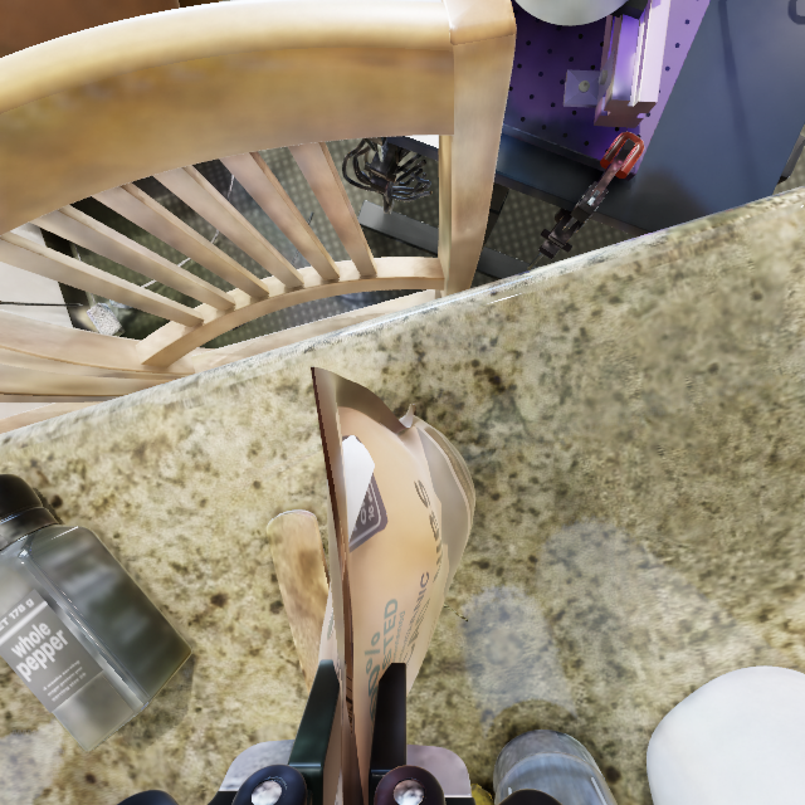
**Question:** How far do I shift left or right to line up with the spice bottle @ 107,648 in cm?
**Answer:** 16.5 cm left.

**Question:** Looking at the image, does the wooden chair @ 96,115 sit to the right of the end effector? Reply YES or NO.
**Answer:** NO.

**Question:** The spice bottle @ 107,648 — how far ahead of the fingertips along the approach axis in cm?
**Answer:** Roughly 13.6 cm.

**Question:** I'd like to know the vertical offset, gripper frame, from my fingers' line to the wooden chair @ 96,115. [cm]
**Answer:** 23.7 cm up.

**Question:** tcp to the wooden chair @ 96,115 along the approach axis, how far
[cm]
**Answer:** Roughly 9.6 cm.

